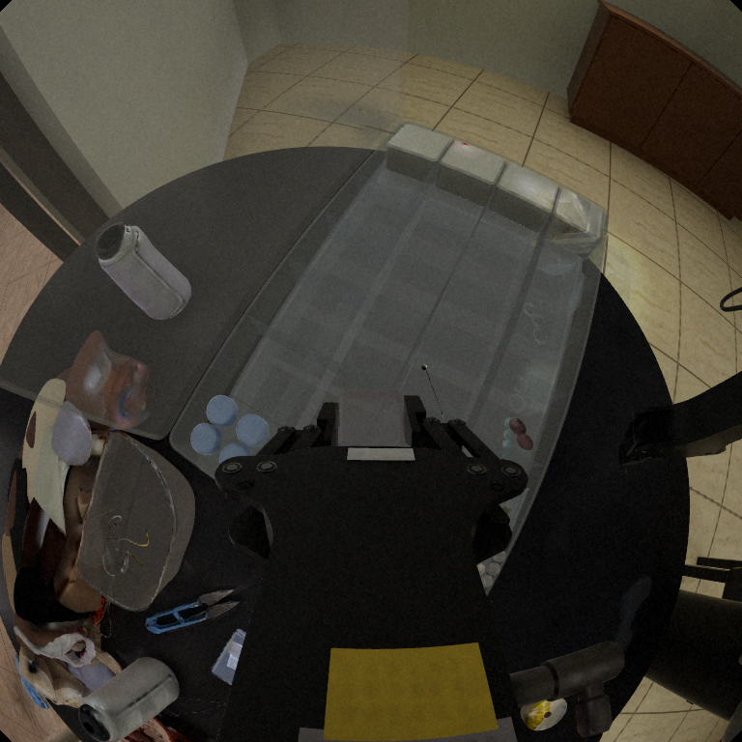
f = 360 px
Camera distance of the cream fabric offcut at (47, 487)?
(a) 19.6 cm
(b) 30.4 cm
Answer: (a)
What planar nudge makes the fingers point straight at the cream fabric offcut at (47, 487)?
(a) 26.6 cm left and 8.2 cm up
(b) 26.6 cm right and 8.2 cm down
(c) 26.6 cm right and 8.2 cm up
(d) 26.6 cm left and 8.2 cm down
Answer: (d)
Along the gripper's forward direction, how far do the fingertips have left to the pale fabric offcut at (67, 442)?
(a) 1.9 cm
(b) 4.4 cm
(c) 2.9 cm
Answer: (c)
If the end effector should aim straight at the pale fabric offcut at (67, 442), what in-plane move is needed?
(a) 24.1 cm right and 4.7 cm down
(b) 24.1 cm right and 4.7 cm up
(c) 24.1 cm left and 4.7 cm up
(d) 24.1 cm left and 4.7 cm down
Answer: (d)
